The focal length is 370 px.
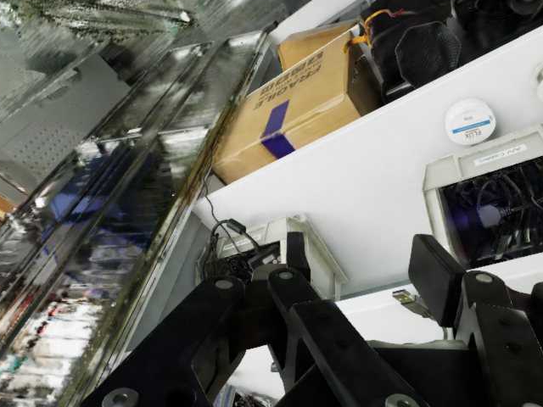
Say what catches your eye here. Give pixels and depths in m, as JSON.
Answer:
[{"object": "round white container", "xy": [473, 112], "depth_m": 0.470}]

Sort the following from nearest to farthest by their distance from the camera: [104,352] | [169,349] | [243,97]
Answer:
[169,349] < [104,352] < [243,97]

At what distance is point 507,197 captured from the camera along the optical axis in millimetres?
500

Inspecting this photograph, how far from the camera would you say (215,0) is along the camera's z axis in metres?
1.468

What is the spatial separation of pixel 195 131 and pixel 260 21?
0.827m

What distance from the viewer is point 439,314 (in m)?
0.129

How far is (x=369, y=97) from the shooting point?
0.773m

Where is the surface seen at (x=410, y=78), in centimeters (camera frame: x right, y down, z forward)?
(25.8, -23.1, 67.8)

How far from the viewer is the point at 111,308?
51.9 cm

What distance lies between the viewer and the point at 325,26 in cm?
116.3

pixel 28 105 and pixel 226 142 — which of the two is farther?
pixel 28 105

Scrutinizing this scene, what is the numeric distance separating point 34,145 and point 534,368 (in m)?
1.408

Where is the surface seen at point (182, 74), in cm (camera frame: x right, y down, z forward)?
(-28.7, -42.0, 122.4)

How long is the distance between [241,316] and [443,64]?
0.666 meters

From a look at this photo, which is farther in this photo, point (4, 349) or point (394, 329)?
point (4, 349)

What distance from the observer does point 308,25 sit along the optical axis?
1.286 meters

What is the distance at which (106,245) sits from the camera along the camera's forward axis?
64.9 cm

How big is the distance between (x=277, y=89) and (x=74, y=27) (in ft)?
4.095
